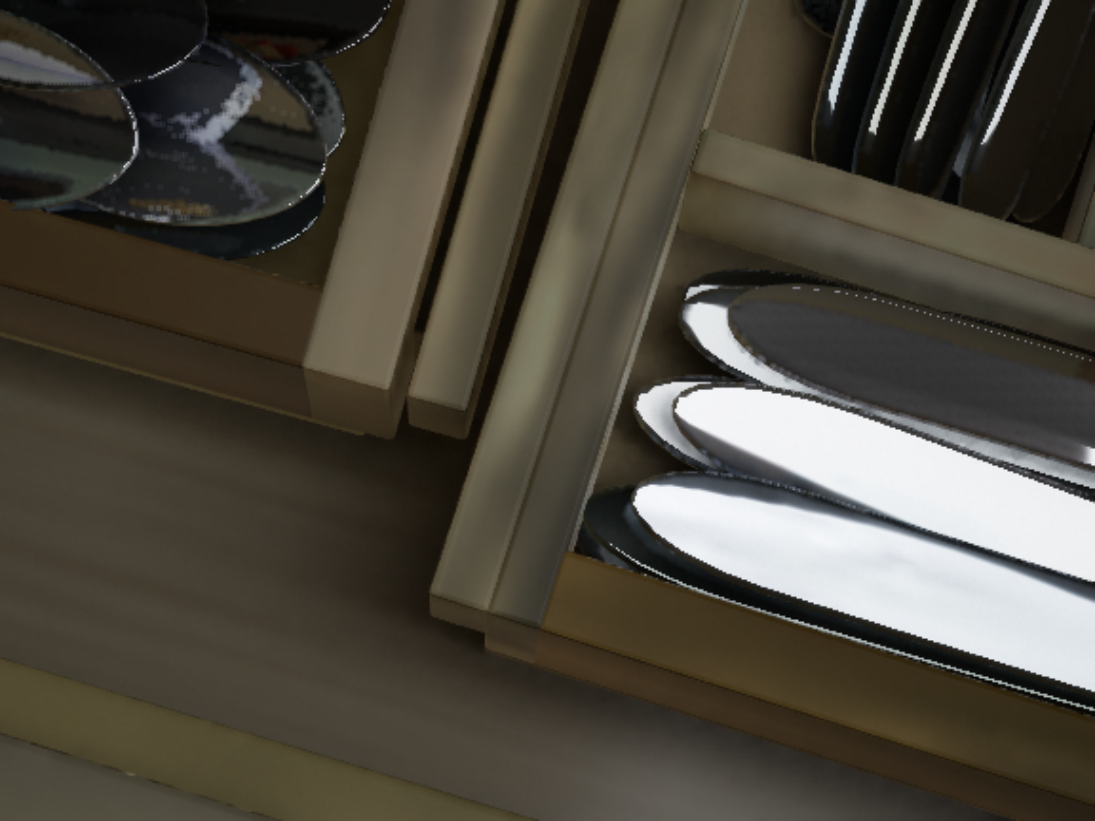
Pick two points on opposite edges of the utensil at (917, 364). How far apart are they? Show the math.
Actual size ≈ 1.8 cm
Edges: (902, 417), (934, 309)
Apparent size = √((934 - 902)² + (417 - 309)²) = 113 px
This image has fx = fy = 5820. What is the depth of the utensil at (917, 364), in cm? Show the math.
Depth = focal length · actual size / apparent size = 5820 · 1.8 / 113 = 92.7 cm
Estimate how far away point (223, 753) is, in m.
0.811
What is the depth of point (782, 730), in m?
0.896
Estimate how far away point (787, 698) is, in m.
0.860
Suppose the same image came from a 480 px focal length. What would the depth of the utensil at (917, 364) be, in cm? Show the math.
Depth = focal length · actual size / apparent size = 480 · 1.8 / 113 = 7.6 cm
